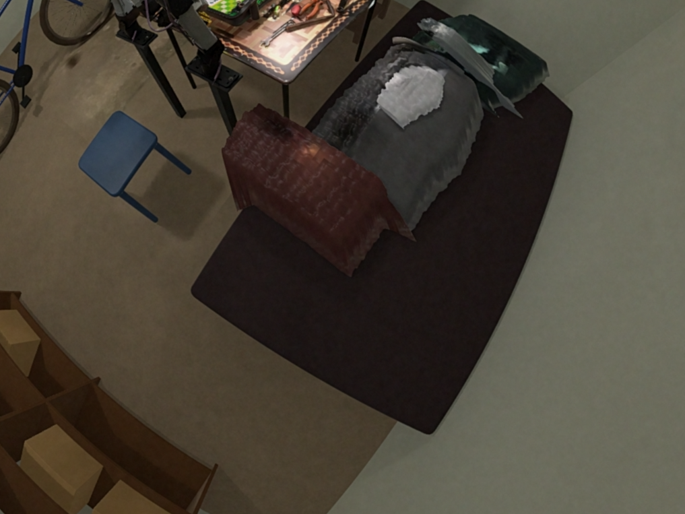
In three-dimensional space, how far apart are the dark grey bedding at [422, 156] and the reddish-brown blanket at [327, 193]? Report lengths in inches.
15.4

Estimate the camera's range to the reddish-brown blanket at [327, 193]. Report lengths in inches.
42.8

Less than 25 in from the camera: is that where the dark grey bedding at [422, 156] is? True or false?
false

please estimate depth for the black plastic crate at [254, 15]
Report lengths in inches.
36.7

depth of the light grey cloth at [409, 85]
Report lengths in inches.
44.3

Figure out the depth difference between pixel [374, 205] and the closer pixel [212, 67]
Report lengths in inches.
10.5

